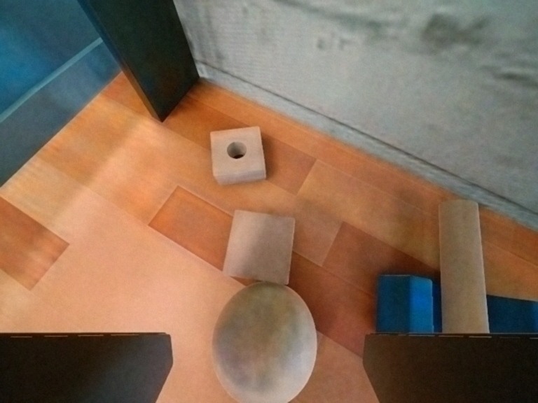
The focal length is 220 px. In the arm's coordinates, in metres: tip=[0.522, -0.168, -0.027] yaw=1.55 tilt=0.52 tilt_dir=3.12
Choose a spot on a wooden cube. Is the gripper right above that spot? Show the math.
Wooden cube: at (253, 243)
Where the gripper would land: (267, 344)
Gap right in the image ~ -0.007 m
Gap up in the image ~ 0.036 m
Image right, in the arm's axes = (cos(yaw), sin(yaw)) = (cos(1.55), sin(1.55)) = (0.021, 1.000)
Image up, in the arm's axes = (-sin(yaw), cos(yaw)) = (-1.000, 0.021)
Move = gap right * image right + gap up * image up = -0.007 * (0.021, 1.000) + 0.036 * (-1.000, 0.021) = (-0.036, -0.006) m
New position = tip + move = (0.522, -0.168) + (-0.036, -0.006) = (0.486, -0.174) m
Length of the move = sqrt((-0.036)**2 + (-0.006)**2) = 0.036 m
Lined up (within 0.02 m)? 0.036 >= 0.02, so no
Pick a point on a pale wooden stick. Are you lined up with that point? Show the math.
Pale wooden stick: at (468, 283)
Where the gripper would land: (267, 344)
Gap right in the image ~ 0.087 m
Gap up in the image ~ 0.020 m
Image right, in the arm's axes = (cos(yaw), sin(yaw)) = (cos(1.55), sin(1.55)) = (0.021, 1.000)
Image up, in the arm's axes = (-sin(yaw), cos(yaw)) = (-1.000, 0.021)
Move = gap right * image right + gap up * image up = 0.087 * (0.021, 1.000) + 0.020 * (-1.000, 0.021) = (-0.018, 0.087) m
New position = tip + move = (0.522, -0.168) + (-0.018, 0.087) = (0.504, -0.081) m
Length of the move = sqrt((-0.018)**2 + 0.087**2) = 0.089 m
Lined up (within 0.02 m)? 0.089 >= 0.02, so no
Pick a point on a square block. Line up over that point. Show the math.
Square block: at (253, 171)
Where the gripper would land: (267, 344)
Gap right in the image ~ -0.009 m
Gap up in the image ~ 0.078 m
Image right, in the arm's axes = (cos(yaw), sin(yaw)) = (cos(1.55), sin(1.55)) = (0.021, 1.000)
Image up, in the arm's axes = (-sin(yaw), cos(yaw)) = (-1.000, 0.021)
Move = gap right * image right + gap up * image up = -0.009 * (0.021, 1.000) + 0.078 * (-1.000, 0.021) = (-0.078, -0.007) m
New position = tip + move = (0.522, -0.168) + (-0.078, -0.007) = (0.444, -0.175) m
Length of the move = sqrt((-0.078)**2 + (-0.007)**2) = 0.078 m
Already lined up (within 0.02 m)? 0.078 >= 0.02, so no
